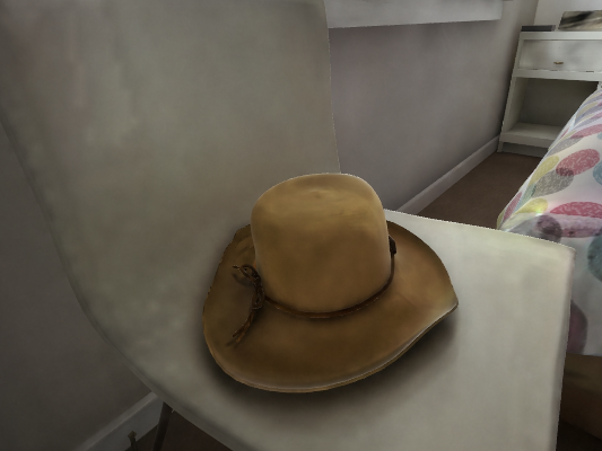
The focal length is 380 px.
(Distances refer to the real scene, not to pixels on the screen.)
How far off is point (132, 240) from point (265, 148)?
0.793ft

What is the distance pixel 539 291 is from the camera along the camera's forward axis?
0.443 meters

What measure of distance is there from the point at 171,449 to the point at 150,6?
31.13 inches

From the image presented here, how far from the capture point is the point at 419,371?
1.167ft

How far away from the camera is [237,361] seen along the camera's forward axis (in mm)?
375

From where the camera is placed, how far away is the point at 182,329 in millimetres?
426

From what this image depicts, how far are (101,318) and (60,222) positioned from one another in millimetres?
101

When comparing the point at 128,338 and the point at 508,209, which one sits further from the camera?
the point at 508,209

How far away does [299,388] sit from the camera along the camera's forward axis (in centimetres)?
32.4

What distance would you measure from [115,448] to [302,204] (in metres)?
0.697

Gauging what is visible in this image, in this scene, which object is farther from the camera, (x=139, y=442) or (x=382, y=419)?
(x=139, y=442)

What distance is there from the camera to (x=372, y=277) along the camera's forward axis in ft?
1.293

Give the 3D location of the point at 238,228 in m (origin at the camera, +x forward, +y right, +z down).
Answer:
(0.543, -0.086, 0.004)

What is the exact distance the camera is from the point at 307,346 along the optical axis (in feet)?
1.193

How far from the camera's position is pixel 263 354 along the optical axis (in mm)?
376

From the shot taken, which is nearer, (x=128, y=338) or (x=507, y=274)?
(x=128, y=338)

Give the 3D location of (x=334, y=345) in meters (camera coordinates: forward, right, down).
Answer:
(0.364, 0.033, 0.115)

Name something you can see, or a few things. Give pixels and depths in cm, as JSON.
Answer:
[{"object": "hat", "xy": [289, 320], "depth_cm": 37.6}]
